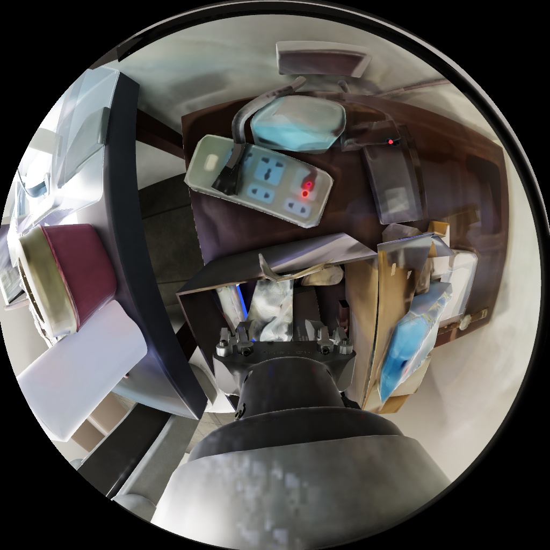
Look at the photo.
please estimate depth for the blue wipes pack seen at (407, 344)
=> About 177 millimeters.
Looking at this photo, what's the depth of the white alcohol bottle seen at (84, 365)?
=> About 91 millimeters.
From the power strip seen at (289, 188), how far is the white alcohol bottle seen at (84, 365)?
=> About 286 millimeters.
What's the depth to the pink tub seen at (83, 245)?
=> About 117 millimeters.
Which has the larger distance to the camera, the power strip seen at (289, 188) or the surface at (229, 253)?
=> The surface at (229, 253).
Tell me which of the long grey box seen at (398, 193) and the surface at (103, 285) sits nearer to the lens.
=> The surface at (103, 285).
